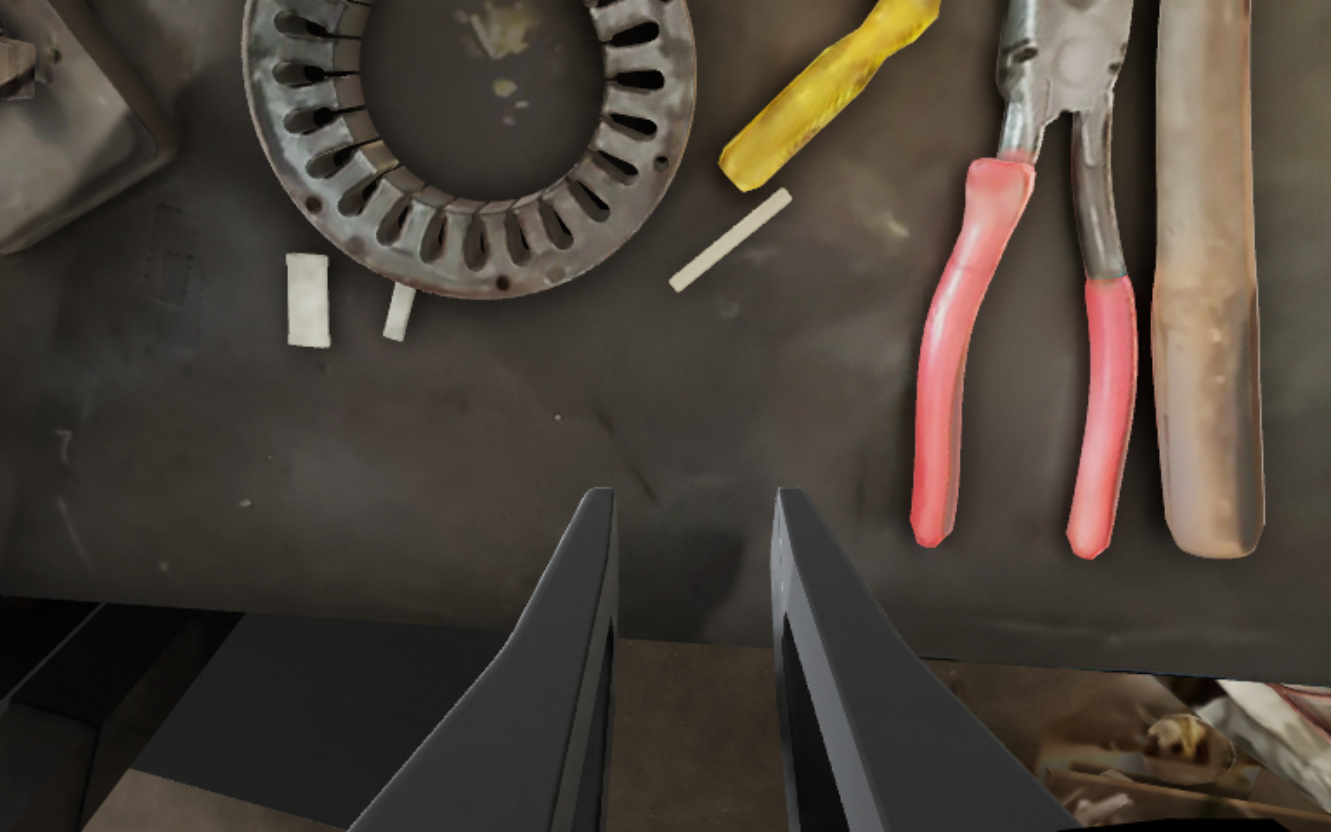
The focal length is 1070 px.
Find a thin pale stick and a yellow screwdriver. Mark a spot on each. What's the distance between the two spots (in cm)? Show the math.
Thin pale stick: pixel (782, 195), depth ≈ 34.2 cm
Yellow screwdriver: pixel (850, 68), depth ≈ 31.5 cm
Difference in the image plane ≈ 3.6 cm
Depth difference = 34.2 - 31.5 = 2.7 cm
Total distance = √(difference in the image plane² + depth difference²) = √(3.6² + 2.7²) = 4.5 cm
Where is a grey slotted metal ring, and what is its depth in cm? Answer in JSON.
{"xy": [527, 271], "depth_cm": 32.3}
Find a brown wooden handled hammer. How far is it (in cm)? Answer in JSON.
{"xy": [1217, 394], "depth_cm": 33.6}
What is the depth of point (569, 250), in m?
0.321
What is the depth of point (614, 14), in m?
0.300
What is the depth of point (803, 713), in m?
0.120
